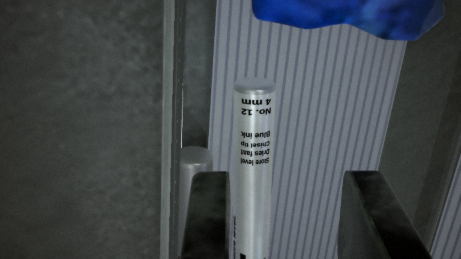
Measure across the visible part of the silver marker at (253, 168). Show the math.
Actual size ~ 1.2 cm
Opposite edges: (233, 168), (272, 168)
Size in the image = 272 - 233 = 39 px
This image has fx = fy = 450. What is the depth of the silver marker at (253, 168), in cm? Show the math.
Distance from the camera = focal length * actual size / size in the image = 450 * 1.2 / 39 = 13.8 cm
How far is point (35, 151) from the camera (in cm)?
14.9
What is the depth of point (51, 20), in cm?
13.4
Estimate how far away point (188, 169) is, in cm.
13.6
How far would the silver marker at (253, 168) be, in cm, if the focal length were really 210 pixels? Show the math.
Distance from the camera = focal length * actual size / size in the image = 210 * 1.2 / 39 = 6.5 cm
